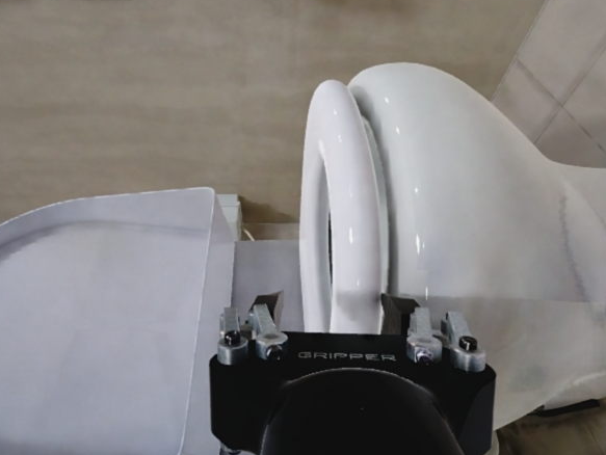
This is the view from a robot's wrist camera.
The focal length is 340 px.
Pixel (430,258) closer than 0.47m to the lens?
Yes.

How far does pixel (274,440) lie from the point of view of this shot in meters? Round it.
0.07

Estimate the camera's range to the toilet seat @ (340,128). I need it in meters. Round it.
0.25

How far away does pixel (189,359) sit from the point where this was shot in meters? Round it.
0.53

Pixel (22,435) is how far from the camera in meters? Round it.
0.43

What depth does the camera see pixel (384,209) at in meters? Round it.
0.55

